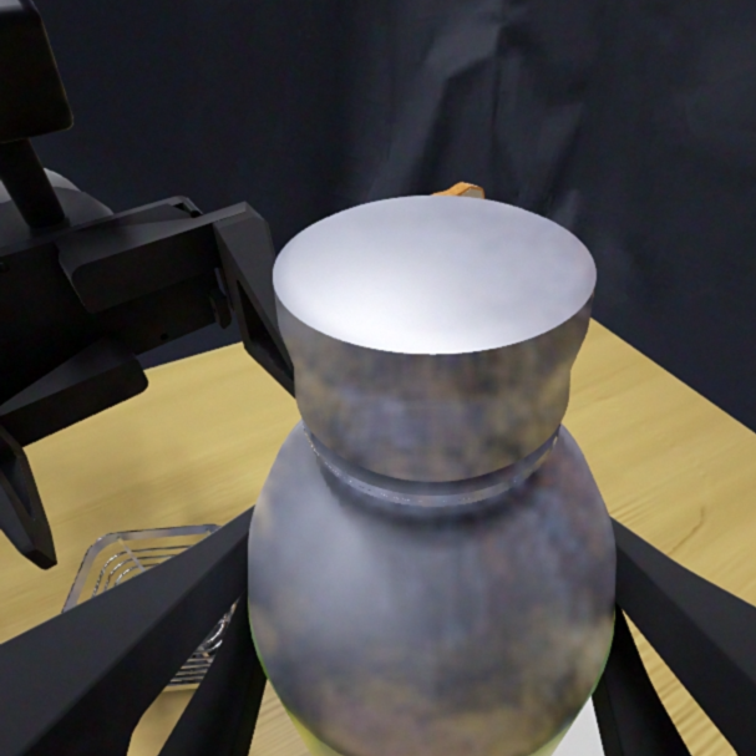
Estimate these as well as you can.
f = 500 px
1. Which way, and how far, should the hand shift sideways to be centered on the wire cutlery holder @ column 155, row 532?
To be in line with the wire cutlery holder @ column 155, row 532, the fingertips should slide 0.185 m to the left.
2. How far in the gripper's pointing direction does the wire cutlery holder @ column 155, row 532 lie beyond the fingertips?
In the pointing direction, the distance still to close between the jaws and the wire cutlery holder @ column 155, row 532 is 0.162 m.
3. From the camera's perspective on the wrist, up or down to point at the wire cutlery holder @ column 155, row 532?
From the wrist cam's viewpoint, getting the tool on the wire cutlery holder @ column 155, row 532 means going down.
